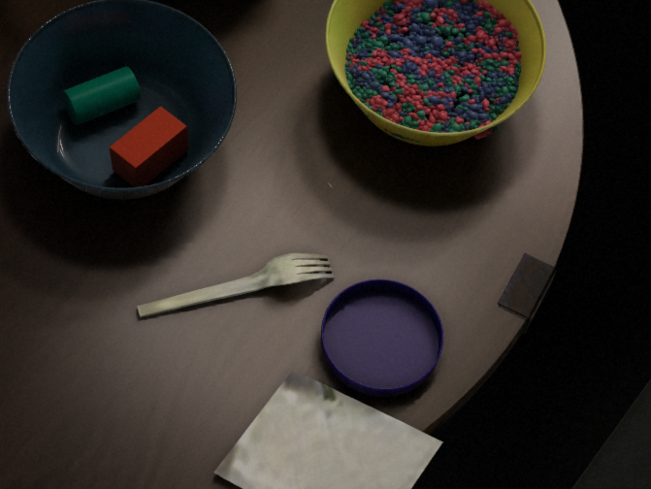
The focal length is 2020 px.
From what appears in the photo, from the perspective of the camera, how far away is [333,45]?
1.59 metres

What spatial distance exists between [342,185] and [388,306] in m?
0.11

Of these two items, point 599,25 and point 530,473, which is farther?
point 599,25

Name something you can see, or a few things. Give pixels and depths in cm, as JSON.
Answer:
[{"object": "gravel", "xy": [398, 57], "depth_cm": 162.4}, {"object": "purple jar lid", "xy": [406, 348], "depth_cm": 153.1}, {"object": "red block", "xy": [158, 145], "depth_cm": 155.9}, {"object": "white plastic fork", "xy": [283, 264], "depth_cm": 154.3}, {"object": "white rectangular sheet", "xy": [282, 461], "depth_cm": 147.9}]

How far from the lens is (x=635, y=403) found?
233.7 cm

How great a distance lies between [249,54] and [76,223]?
21.0 cm

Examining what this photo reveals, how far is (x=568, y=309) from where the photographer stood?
278.3 centimetres

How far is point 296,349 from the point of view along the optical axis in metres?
1.53

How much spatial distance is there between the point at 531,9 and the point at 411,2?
100mm

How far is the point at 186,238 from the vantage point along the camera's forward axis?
5.133 ft

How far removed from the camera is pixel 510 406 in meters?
2.71

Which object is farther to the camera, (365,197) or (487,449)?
(487,449)

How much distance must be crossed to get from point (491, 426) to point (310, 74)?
3.724ft

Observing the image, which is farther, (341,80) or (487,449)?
(487,449)

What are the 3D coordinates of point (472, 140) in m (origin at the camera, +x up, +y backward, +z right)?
(0.084, -1.627, 0.119)

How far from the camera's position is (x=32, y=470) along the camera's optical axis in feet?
4.80

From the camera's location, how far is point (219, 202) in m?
1.58

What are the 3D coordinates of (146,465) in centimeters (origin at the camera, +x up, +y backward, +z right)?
(-16.1, -147.2, -13.1)
